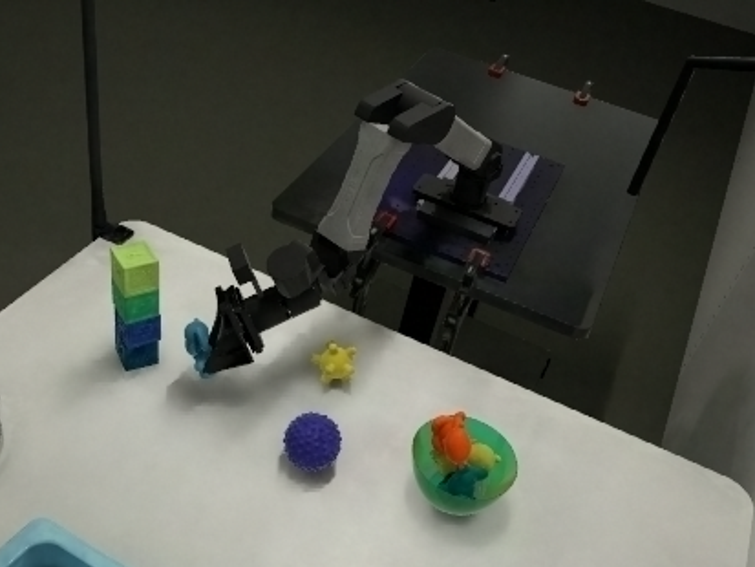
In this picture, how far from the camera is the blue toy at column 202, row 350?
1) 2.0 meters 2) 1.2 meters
2
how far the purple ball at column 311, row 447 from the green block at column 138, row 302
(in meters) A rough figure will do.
0.3 meters.
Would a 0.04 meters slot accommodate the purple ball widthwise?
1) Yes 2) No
2
